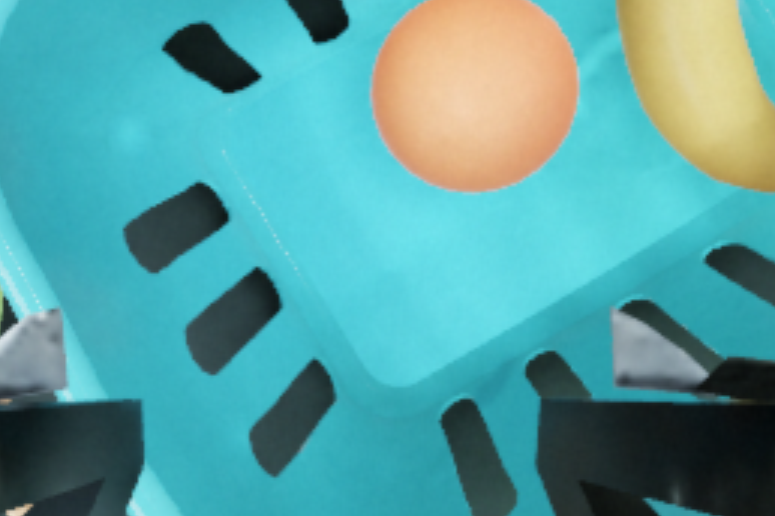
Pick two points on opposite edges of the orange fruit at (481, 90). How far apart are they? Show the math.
Actual size ≈ 5.8 cm
Edge pixels: (370, 90), (579, 90)
Apparent size = 579 − 370 = 209 px
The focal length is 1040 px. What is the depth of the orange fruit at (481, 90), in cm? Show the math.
Depth = focal length × actual size / apparent size = 1040 × 5.8 / 209 = 28.9 cm
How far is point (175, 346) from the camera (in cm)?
24.8
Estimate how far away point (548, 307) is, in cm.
33.0
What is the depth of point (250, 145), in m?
0.329
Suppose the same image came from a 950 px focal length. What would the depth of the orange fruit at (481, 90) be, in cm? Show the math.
Depth = focal length × actual size / apparent size = 950 × 5.8 / 209 = 26.4 cm
